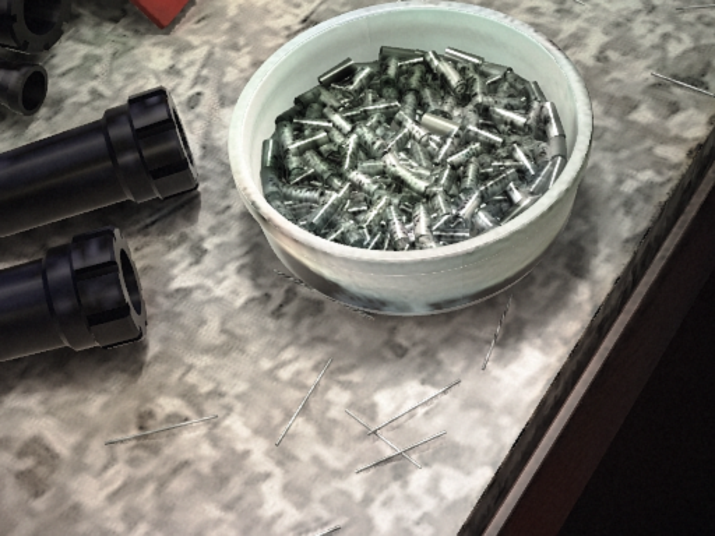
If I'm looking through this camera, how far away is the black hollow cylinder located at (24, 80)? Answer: Roughly 12.6 inches from the viewpoint.
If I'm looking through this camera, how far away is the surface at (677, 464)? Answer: Roughly 29.3 inches from the viewpoint.
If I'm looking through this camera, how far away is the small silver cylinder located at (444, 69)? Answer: Roughly 11.8 inches from the viewpoint.
